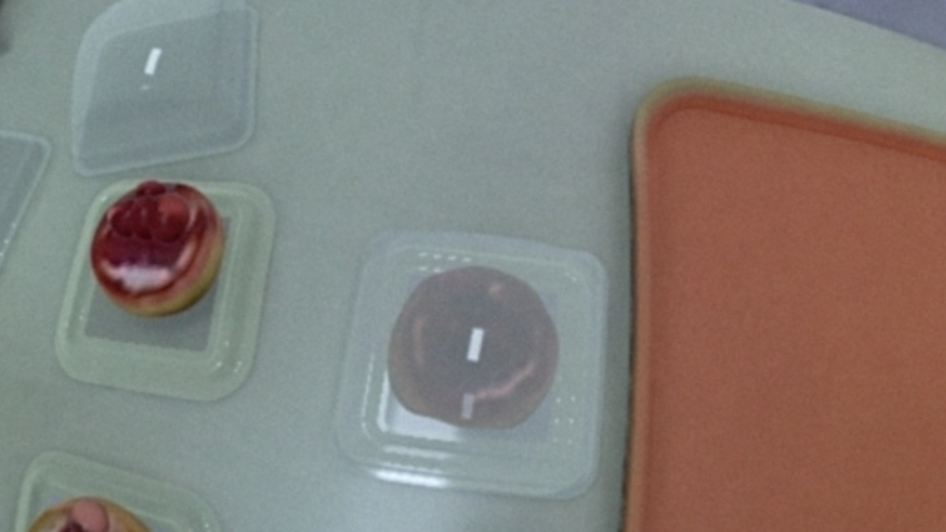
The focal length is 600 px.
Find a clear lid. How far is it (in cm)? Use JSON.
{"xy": [527, 334], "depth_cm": 13.2}
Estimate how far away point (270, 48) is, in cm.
21.4
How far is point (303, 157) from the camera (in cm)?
19.3
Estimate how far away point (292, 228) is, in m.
0.182
